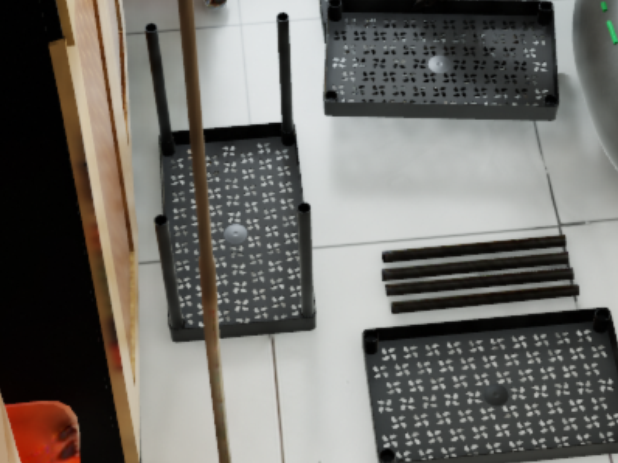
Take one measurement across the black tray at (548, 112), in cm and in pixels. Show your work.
True span ~ 36.9 cm
Opposite edges: (324, 56), (557, 61)
Apparent span = sqrt((557 - 324)**2 + (61 - 56)**2) = 233 px
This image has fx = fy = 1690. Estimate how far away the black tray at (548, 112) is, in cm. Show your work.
Distance = focal length * true span / apparent span = 1690 * 36.9 / 233 = 267.6 cm
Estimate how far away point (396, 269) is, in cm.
251.5
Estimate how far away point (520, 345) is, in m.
2.455
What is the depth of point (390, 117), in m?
2.622
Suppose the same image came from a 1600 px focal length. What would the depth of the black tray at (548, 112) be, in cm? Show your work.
Distance = focal length * true span / apparent span = 1600 * 36.9 / 233 = 253.4 cm
